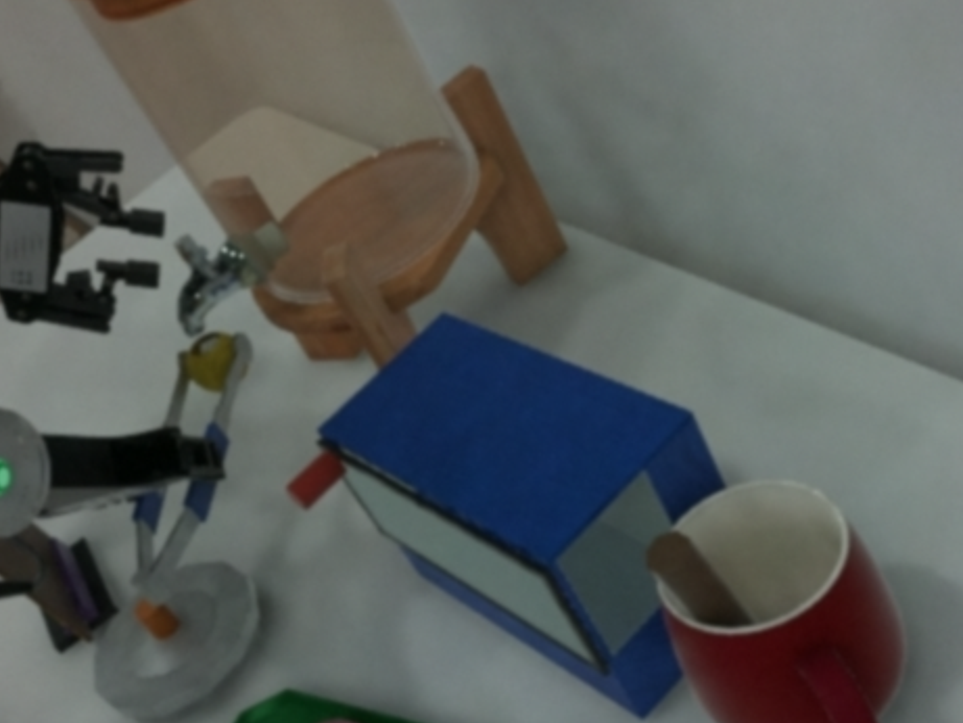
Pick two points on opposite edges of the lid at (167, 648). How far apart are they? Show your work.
Actual size: about 10.1 cm
Edge pixels: (111, 705), (242, 574)
Size in pixels = sqrt((242 - 111)^2 + (705 - 574)^2) = 185 px
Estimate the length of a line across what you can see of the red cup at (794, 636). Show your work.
Actual size: about 8.8 cm
Edge pixels: (691, 688), (889, 589)
Size in pixels = sqrt((889 - 691)^2 + (688 - 589)^2) = 221 px
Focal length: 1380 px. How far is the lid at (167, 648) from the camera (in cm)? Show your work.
Distance from the camera = focal length * actual size / size in pixels = 1380 * 10.1 / 185 = 75.3 cm
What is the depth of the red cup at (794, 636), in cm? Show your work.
Distance from the camera = focal length * actual size / size in pixels = 1380 * 8.8 / 221 = 55.0 cm
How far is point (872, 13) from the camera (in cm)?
55.7
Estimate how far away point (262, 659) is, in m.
0.76
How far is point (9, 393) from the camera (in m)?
1.10
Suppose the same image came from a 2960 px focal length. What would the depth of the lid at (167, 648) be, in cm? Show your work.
Distance from the camera = focal length * actual size / size in pixels = 2960 * 10.1 / 185 = 161.6 cm
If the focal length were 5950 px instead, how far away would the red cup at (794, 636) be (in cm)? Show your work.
Distance from the camera = focal length * actual size / size in pixels = 5950 * 8.8 / 221 = 236.9 cm
